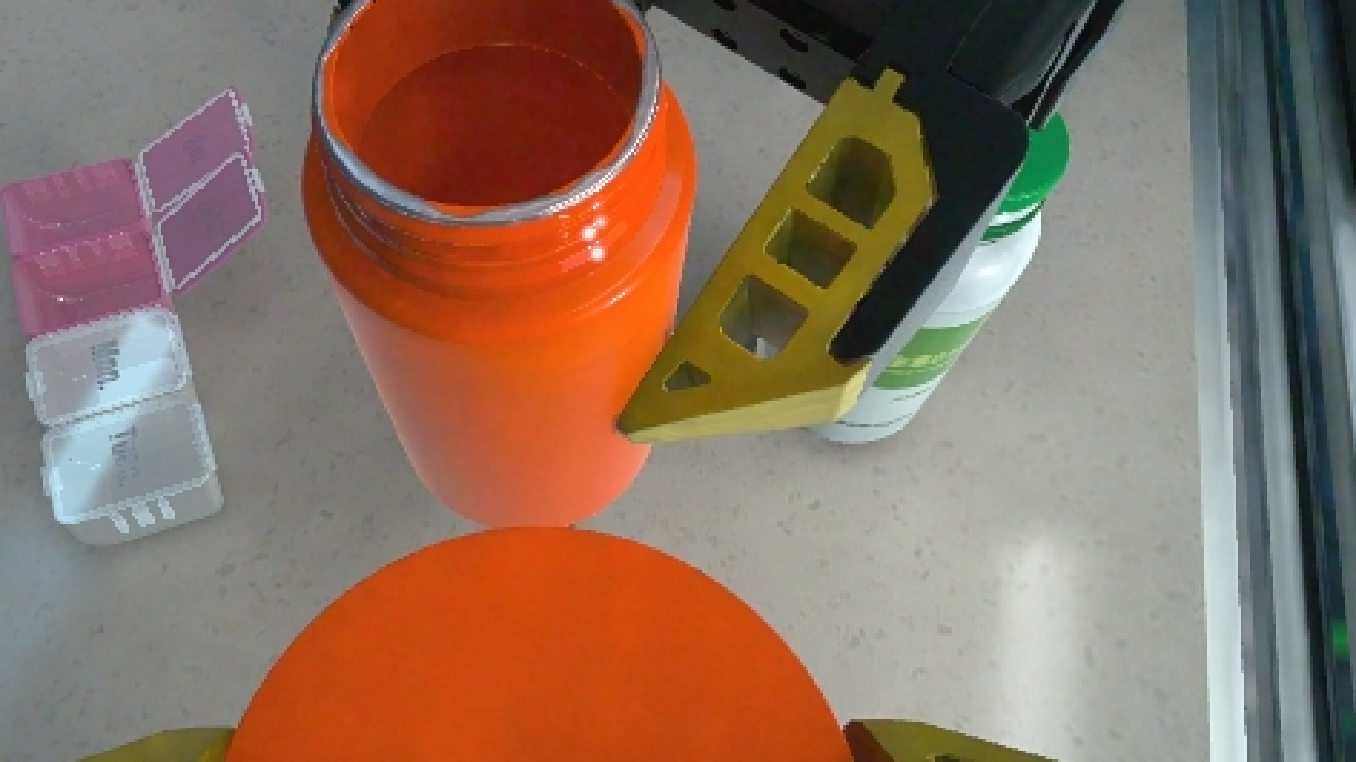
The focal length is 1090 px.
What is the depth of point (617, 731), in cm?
8.5
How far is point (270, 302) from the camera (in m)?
0.331
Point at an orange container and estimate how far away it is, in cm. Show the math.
Pixel: (548, 307)
Edges: (304, 210), (685, 260)
Span in the image = √((685 − 304)² + (260 − 210)²) = 384 px
Actual span ≈ 4.9 cm
Depth = focal length × actual span ÷ span in the image = 1090 × 4.9 ÷ 384 = 13.9 cm
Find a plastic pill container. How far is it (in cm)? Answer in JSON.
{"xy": [81, 385], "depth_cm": 28.6}
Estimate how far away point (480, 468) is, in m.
0.178
